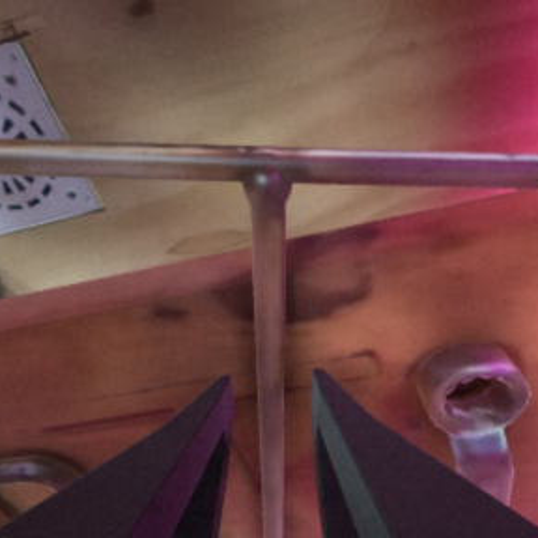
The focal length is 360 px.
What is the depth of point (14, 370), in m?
0.110
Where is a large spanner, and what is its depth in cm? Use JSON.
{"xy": [481, 447], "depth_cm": 11.0}
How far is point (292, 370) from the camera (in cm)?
11.1
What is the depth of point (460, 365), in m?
0.098
